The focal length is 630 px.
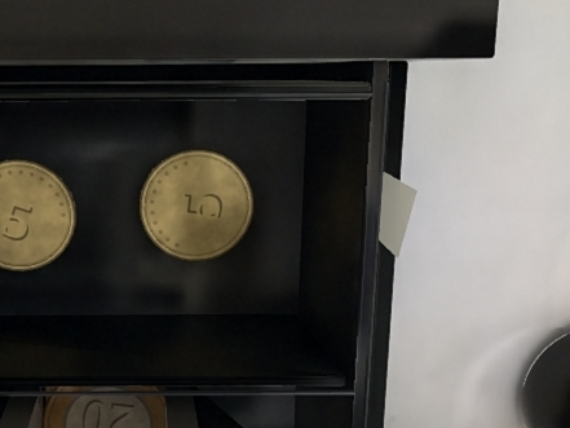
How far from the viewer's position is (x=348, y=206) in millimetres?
128

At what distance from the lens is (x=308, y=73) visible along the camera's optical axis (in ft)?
0.491

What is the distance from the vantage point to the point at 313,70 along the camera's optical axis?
0.479 ft

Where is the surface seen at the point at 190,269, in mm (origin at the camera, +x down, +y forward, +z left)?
(14, 154, 23)

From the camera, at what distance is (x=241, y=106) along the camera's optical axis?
0.486 ft

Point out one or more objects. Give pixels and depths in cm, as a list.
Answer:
- gold coin (204, 185): 14.8 cm

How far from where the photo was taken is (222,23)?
10.4cm

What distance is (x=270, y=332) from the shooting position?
0.489ft

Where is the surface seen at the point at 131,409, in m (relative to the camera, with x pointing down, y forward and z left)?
(0.043, 0.139, 0.034)

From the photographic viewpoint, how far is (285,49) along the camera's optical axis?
0.107 meters

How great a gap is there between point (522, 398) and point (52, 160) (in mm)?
161

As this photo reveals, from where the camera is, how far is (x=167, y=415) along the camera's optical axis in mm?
129
